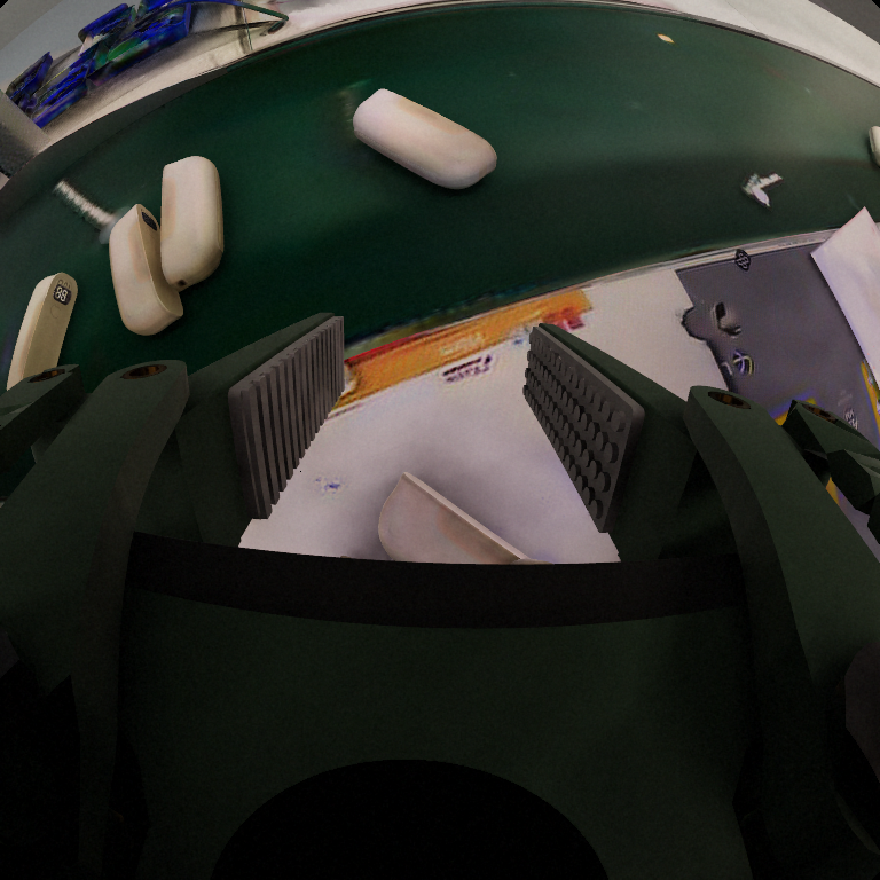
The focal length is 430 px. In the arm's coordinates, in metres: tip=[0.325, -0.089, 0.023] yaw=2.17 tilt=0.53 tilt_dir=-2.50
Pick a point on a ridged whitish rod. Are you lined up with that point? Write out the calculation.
Ridged whitish rod: at (100, 210)
Where the gripper would land: (434, 415)
Gap right in the picture ~ -0.305 m
Gap up in the picture ~ 0.178 m
Picture right, in the arm's axes = (cos(yaw), sin(yaw)) = (cos(2.17), sin(2.17)) = (-0.564, 0.826)
Picture up, in the arm's axes = (-sin(yaw), cos(yaw)) = (-0.826, -0.564)
Move = gap right * picture right + gap up * picture up = -0.305 * (-0.564, 0.826) + 0.178 * (-0.826, -0.564) = (0.025, -0.352) m
Goal = tip + move = (0.325, -0.089) + (0.025, -0.352) = (0.350, -0.441) m
Length of the move = sqrt(0.025**2 + (-0.352)**2) = 0.353 m
Lined up (within 0.02 m)? 0.353 >= 0.02, so no
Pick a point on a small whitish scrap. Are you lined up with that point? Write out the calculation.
Small whitish scrap: at (760, 185)
Where the gripper would land: (434, 415)
Gap right in the picture ~ 0.289 m
Gap up in the picture ~ 0.236 m
Picture right, in the arm's axes = (cos(yaw), sin(yaw)) = (cos(2.17), sin(2.17)) = (-0.564, 0.826)
Picture up, in the arm's axes = (-sin(yaw), cos(yaw)) = (-0.826, -0.564)
Move = gap right * picture right + gap up * picture up = 0.289 * (-0.564, 0.826) + 0.236 * (-0.826, -0.564) = (-0.358, 0.106) m
Goal = tip + move = (0.325, -0.089) + (-0.358, 0.106) = (-0.033, 0.017) m
Length of the move = sqrt((-0.358)**2 + 0.106**2) = 0.373 m
Lined up (within 0.02 m)? 0.373 >= 0.02, so no
